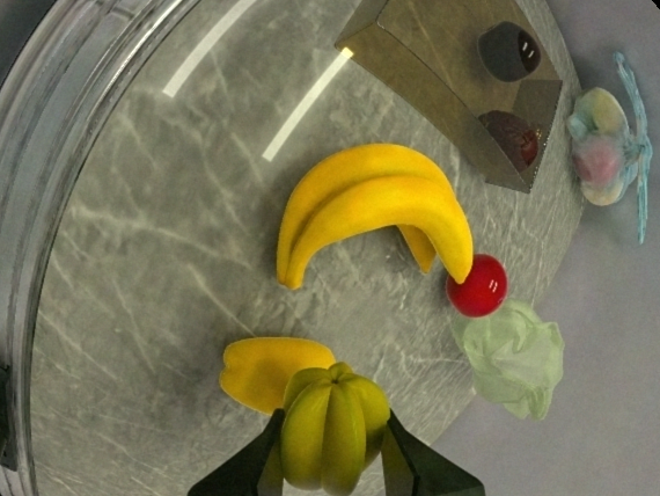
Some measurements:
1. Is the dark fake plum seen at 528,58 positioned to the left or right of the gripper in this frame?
Right.
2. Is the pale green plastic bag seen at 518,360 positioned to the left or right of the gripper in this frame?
Right.
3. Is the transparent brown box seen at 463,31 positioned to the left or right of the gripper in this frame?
Right.
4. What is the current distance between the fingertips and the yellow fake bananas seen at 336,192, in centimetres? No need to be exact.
14 centimetres.
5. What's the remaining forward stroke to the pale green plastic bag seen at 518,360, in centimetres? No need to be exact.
19 centimetres.
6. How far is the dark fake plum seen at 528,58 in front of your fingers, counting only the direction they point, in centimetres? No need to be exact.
3 centimetres.
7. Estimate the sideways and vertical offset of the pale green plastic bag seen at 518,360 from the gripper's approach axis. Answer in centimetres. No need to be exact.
27 centimetres to the right, 4 centimetres down.
